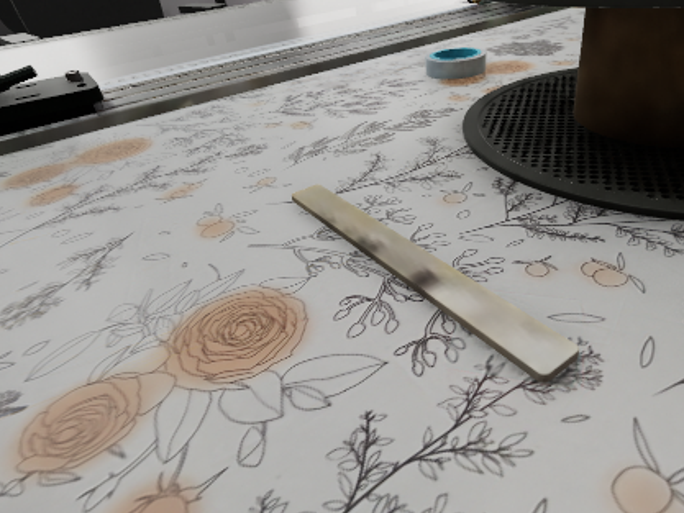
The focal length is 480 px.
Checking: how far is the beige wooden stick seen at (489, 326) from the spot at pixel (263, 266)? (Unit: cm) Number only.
8.1
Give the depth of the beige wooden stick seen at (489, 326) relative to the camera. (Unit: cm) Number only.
11.8
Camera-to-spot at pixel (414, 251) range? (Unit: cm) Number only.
15.1
